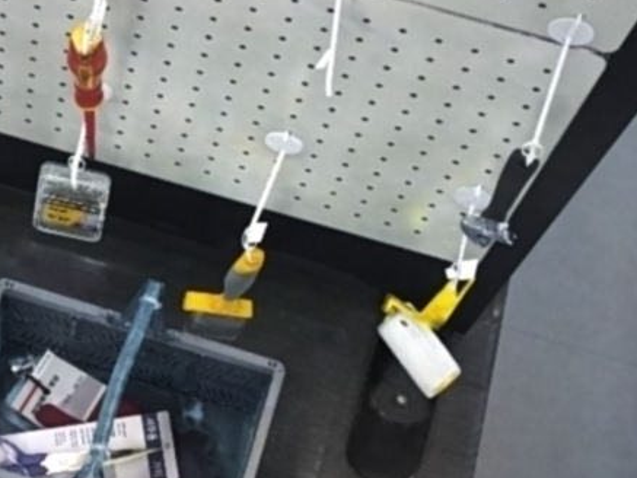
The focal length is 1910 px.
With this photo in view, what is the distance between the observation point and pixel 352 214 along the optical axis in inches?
70.28

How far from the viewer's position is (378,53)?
1.531m

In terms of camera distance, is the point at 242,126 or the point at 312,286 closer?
the point at 242,126

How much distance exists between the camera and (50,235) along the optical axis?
2.050 metres

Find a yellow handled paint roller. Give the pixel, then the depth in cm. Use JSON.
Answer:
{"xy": [427, 354], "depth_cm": 179.2}

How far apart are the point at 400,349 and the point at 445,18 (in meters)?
0.432

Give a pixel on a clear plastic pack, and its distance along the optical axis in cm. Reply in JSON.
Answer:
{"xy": [91, 200], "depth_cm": 171.2}

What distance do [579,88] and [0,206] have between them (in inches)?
30.43

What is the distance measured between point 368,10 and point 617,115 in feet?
0.869

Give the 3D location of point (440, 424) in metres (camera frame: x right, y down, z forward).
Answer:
(0.130, 0.198, 2.040)

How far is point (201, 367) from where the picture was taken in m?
1.914

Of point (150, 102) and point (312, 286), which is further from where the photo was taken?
point (312, 286)

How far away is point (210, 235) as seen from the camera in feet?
6.691

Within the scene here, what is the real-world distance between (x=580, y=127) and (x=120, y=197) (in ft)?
1.845

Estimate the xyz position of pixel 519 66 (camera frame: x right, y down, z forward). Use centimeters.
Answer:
(15.6, -13.4, 150.5)

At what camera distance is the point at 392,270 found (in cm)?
199.9

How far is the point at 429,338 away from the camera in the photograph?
179.9 centimetres

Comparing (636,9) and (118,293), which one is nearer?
(636,9)

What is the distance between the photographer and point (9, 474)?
177.8 cm
